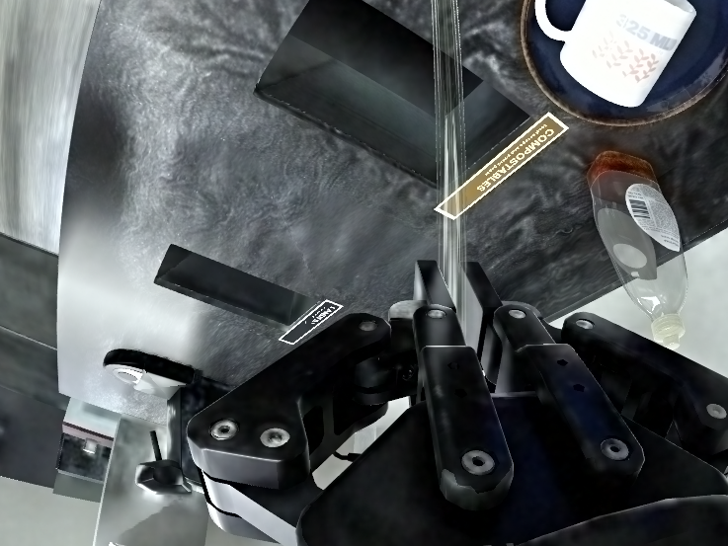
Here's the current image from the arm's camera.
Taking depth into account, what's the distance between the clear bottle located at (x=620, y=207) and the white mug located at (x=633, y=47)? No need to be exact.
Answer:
Around 0.18 m.
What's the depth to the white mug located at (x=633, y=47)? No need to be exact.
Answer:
Roughly 0.29 m from the viewpoint.
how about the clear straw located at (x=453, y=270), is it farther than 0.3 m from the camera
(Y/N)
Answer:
N.
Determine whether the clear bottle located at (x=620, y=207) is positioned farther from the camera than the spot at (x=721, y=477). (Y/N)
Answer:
Y.
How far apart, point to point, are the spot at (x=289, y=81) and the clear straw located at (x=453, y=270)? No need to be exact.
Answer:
0.42 m
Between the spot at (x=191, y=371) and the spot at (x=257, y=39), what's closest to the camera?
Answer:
That's the spot at (x=257, y=39).
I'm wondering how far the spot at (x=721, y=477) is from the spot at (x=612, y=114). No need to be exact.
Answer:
0.43 m
